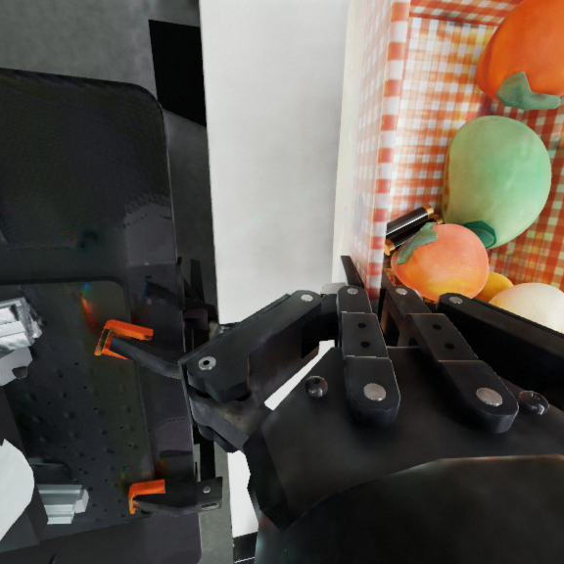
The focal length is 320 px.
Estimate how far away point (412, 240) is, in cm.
20.3
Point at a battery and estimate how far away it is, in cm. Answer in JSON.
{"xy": [405, 221], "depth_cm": 21.9}
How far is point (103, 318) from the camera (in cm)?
28.4
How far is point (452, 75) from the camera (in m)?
0.204
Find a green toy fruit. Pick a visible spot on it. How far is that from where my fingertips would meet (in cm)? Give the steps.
Where the fingertips would meet: pixel (357, 273), depth ≈ 17.0 cm
Green toy fruit: pixel (495, 177), depth ≈ 18.1 cm
Forward = object depth − fingertip depth = 18.1 − 17.0 = 1.1 cm
Right of the fingertips ≈ 8.2 cm
Down from the fingertips ≈ -5.5 cm
Total distance = √(forward² + right² + down²) = √(1.1² + 8.2² + (-5.5)²) = 9.9 cm
